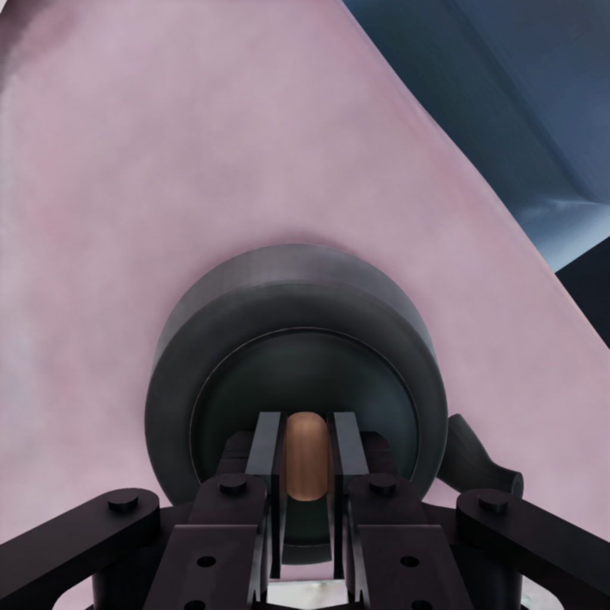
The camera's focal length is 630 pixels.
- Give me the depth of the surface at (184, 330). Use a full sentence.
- In camera coordinates, the surface at (184, 330) has a depth of 17.4 cm.
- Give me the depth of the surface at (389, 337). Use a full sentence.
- In camera coordinates, the surface at (389, 337) has a depth of 17.4 cm.
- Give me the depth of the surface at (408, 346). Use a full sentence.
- In camera coordinates, the surface at (408, 346) has a depth of 17.5 cm.
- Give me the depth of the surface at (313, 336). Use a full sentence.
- In camera coordinates, the surface at (313, 336) has a depth of 15.7 cm.
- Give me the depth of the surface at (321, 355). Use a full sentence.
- In camera coordinates, the surface at (321, 355) has a depth of 15.7 cm.
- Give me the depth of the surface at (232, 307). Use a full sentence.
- In camera coordinates, the surface at (232, 307) has a depth of 17.2 cm.
